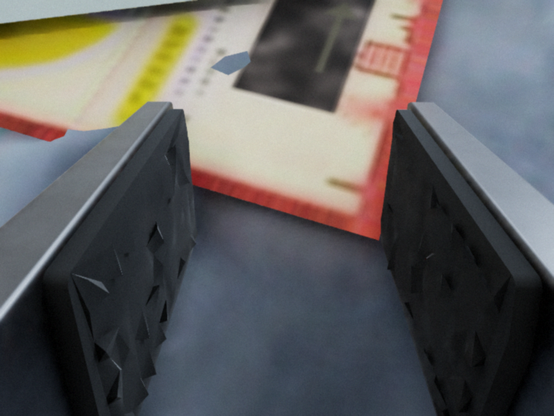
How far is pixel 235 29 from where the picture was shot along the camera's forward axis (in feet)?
0.383

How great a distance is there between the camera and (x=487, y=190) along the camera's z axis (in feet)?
0.147

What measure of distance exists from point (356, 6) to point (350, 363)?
0.088 meters

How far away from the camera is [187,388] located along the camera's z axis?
3.51 inches

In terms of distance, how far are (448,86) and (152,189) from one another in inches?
3.47

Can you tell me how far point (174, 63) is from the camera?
0.112m

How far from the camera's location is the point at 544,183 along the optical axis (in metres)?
0.102

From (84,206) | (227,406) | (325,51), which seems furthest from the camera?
(325,51)

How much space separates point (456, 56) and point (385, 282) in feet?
0.210

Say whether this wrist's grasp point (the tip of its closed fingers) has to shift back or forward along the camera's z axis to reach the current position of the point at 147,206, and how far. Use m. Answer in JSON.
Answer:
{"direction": "back", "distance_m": 0.026}

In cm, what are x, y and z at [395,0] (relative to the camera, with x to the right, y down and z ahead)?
(3.1, -5.4, 12.0)

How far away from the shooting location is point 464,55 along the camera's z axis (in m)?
0.118

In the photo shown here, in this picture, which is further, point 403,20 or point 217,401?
point 403,20

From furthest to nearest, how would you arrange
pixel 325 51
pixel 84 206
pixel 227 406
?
pixel 325 51, pixel 227 406, pixel 84 206

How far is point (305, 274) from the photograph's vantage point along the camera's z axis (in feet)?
0.318

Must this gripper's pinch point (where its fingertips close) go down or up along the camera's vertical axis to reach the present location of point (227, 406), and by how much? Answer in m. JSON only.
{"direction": "down", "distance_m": 0.043}

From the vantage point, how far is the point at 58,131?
0.340ft

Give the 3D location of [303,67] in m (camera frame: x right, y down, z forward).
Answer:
(0.006, -0.034, 0.110)

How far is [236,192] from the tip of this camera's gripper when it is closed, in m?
0.021

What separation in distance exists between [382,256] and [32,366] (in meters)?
0.074

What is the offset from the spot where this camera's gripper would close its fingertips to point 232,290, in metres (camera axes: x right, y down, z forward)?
(-0.011, 0.022, 0.018)

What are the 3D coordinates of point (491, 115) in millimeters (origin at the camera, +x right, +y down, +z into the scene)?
(51, -22, 110)

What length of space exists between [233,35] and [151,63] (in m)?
0.022

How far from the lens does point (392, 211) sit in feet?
0.237

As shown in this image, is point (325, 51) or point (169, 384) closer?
point (169, 384)
